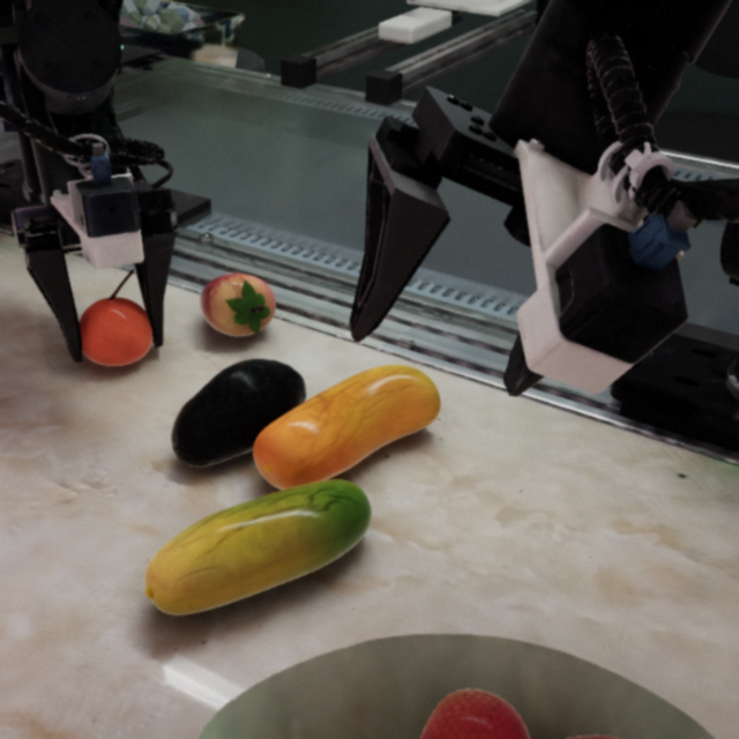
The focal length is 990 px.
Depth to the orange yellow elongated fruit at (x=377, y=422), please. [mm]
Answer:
579
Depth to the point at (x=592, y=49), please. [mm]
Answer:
322
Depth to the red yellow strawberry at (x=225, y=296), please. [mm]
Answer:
686
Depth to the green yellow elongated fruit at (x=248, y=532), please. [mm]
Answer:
475
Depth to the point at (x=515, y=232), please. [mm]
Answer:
373
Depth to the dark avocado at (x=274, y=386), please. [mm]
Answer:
587
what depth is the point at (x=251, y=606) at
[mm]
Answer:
488
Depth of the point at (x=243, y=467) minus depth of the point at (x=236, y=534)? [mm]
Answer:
111
